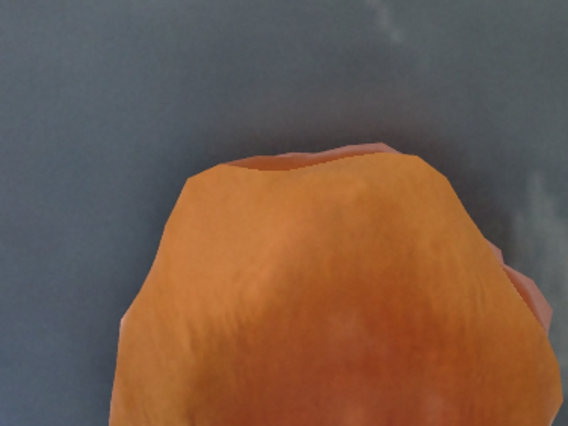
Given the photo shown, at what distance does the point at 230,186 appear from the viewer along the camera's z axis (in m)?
0.098

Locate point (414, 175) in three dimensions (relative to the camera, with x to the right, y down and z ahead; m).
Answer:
(0.018, -0.005, 0.094)

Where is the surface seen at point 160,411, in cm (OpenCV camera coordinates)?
(-1.8, 2.9, 10.2)

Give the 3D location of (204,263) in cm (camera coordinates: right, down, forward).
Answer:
(-1.1, 0.7, 9.7)

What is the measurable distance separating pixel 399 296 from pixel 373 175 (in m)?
0.017

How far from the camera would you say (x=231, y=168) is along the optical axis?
0.098m

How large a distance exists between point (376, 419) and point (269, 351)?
1.9 cm

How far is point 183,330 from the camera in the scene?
0.326ft

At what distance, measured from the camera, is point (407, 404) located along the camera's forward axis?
0.094m

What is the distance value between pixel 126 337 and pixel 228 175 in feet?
0.098

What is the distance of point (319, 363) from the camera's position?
9.3cm

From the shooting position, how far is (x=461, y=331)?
92 mm

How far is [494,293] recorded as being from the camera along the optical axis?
0.318 ft

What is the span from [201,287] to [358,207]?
2.6cm

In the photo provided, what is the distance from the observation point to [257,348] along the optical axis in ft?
0.305

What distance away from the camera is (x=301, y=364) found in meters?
0.093
